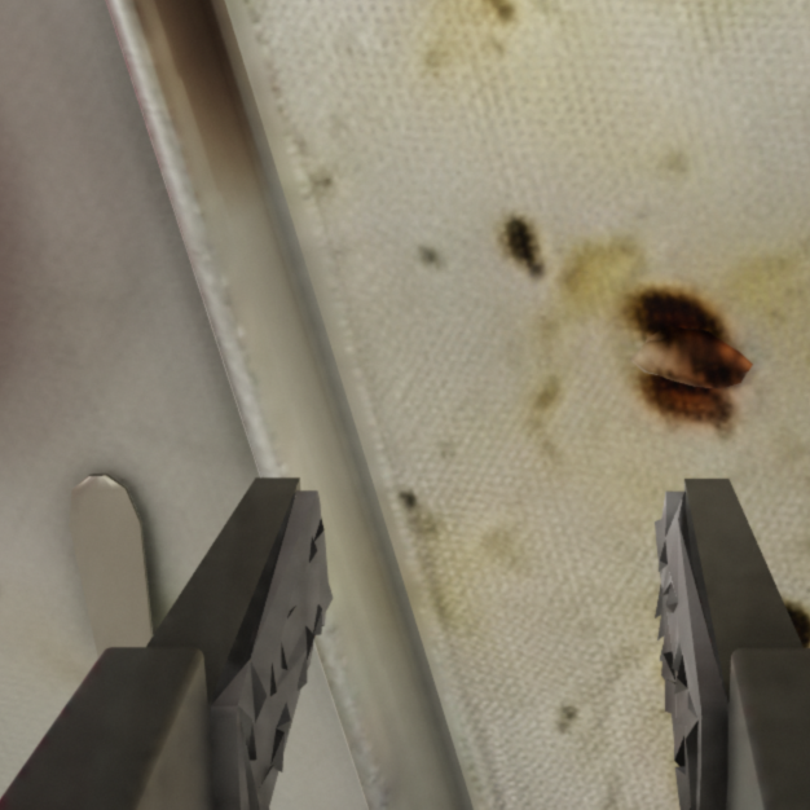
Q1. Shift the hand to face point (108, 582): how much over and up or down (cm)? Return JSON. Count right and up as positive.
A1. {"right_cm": -9.1, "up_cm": -8.5}

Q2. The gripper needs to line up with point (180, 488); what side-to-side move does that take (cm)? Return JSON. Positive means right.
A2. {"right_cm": -7.4}

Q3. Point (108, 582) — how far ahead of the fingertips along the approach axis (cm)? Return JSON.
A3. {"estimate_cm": 15.0}

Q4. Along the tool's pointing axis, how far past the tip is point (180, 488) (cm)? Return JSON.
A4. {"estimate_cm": 15.3}

